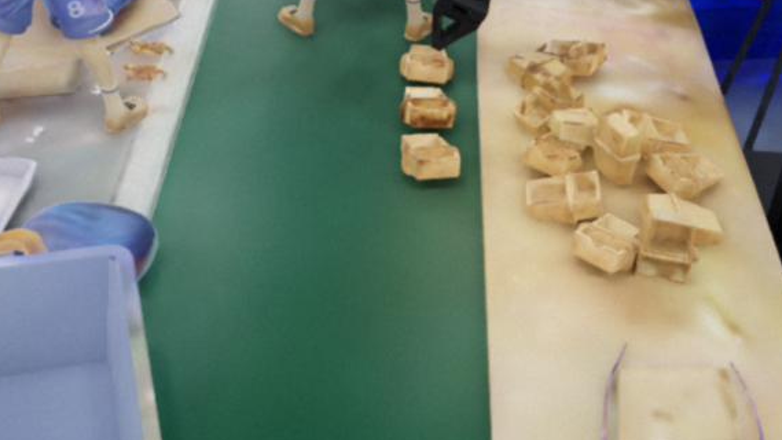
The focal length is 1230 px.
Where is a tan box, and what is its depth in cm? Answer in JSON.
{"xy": [694, 169], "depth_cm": 154.9}
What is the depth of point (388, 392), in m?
1.231
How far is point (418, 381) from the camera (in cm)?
124.6
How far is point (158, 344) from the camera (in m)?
1.268
